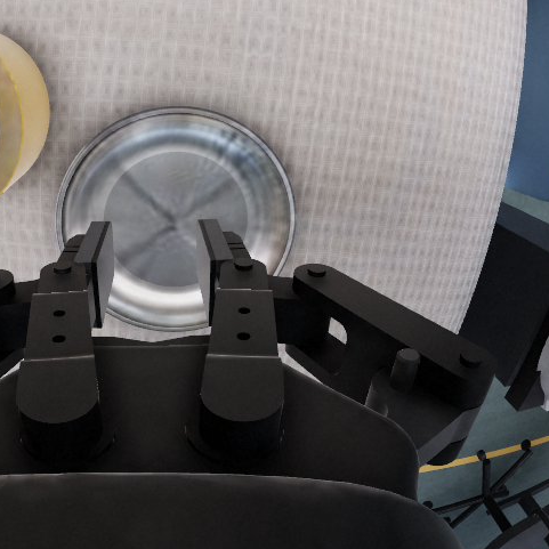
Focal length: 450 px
Q: Can you tell how far the surface at (251,245) is from the camera (centimetres)?
A: 27.5 cm
Q: how far away is the surface at (178,80) from the camera in this shot
Report lengths in centimetres.
A: 22.2 cm
Q: What distance separates the surface at (306,309) from the camera (centimetres)?
A: 11.6 cm
